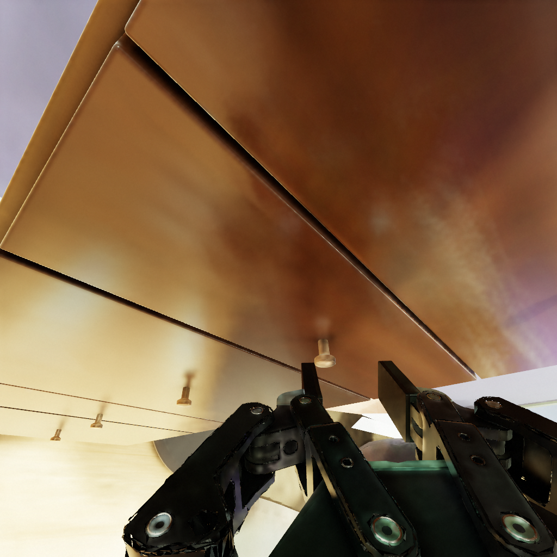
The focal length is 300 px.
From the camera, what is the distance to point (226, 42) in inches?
2.74

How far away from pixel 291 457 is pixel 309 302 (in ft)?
0.256

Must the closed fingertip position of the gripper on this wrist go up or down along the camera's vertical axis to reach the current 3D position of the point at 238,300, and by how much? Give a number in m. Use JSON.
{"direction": "up", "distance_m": 0.043}

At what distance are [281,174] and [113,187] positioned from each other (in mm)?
58

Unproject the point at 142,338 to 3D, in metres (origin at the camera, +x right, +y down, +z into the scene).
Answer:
(-0.091, 0.040, 0.198)

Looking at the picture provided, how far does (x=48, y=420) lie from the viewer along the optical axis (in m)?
0.421

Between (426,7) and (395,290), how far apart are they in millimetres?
116

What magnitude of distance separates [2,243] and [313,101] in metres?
0.137

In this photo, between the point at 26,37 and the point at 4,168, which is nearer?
the point at 26,37

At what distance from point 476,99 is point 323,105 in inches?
1.62

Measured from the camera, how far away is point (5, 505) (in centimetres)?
52.1

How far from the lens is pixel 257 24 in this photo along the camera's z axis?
2.63 inches

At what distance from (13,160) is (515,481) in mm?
783

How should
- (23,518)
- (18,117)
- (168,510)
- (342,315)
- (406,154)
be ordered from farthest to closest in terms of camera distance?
(23,518) > (18,117) > (342,315) > (406,154) > (168,510)

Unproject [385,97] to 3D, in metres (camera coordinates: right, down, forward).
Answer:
(0.029, -0.049, 0.079)

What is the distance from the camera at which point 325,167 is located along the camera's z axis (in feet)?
0.316

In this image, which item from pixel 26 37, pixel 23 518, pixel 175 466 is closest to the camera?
pixel 26 37

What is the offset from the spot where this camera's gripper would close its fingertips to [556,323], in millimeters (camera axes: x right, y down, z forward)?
(141, -26, 29)

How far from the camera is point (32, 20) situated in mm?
388

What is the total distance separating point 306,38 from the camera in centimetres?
6.9

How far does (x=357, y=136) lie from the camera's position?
0.289 ft

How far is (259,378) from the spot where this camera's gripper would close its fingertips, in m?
0.129

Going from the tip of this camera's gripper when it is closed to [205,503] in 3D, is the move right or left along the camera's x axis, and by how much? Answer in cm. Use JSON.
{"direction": "left", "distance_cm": 5.3}

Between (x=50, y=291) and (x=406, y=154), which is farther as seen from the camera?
(x=50, y=291)

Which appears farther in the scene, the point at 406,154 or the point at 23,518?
the point at 23,518

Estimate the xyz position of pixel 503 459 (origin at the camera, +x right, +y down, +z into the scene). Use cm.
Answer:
(7.8, 6.3, 10.2)

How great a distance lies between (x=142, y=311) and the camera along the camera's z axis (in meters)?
0.170
